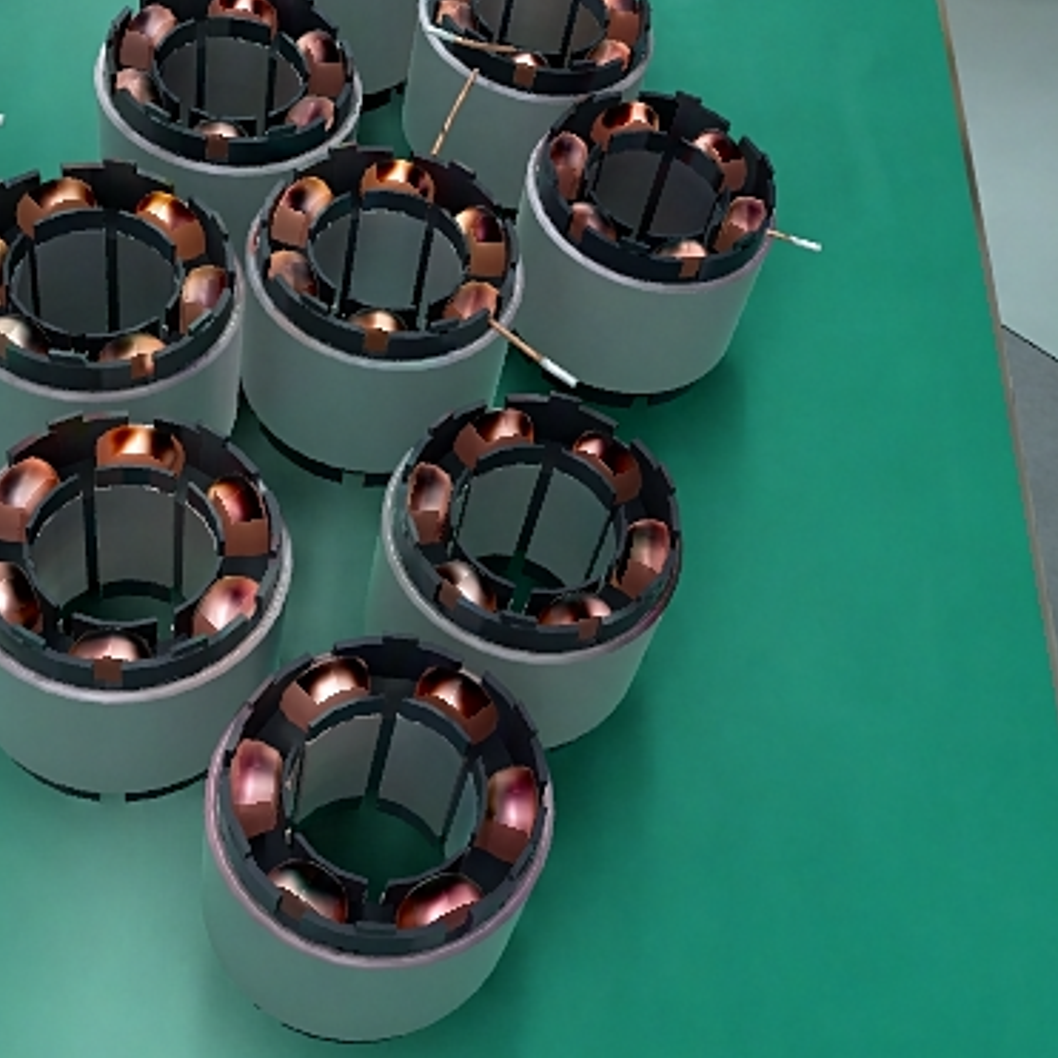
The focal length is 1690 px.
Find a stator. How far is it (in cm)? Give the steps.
Location: (460, 520)
Endpoints: (396, 466), (653, 632)
Apparent span = √((653 - 396)² + (632 - 466)²) = 306 px
Real span ≈ 4.4 cm
Distance from the camera = focal length · real span / apparent span = 1690 · 4.4 / 306 = 24.3 cm
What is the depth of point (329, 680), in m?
0.22
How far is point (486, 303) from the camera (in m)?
0.27
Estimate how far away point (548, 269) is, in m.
0.29
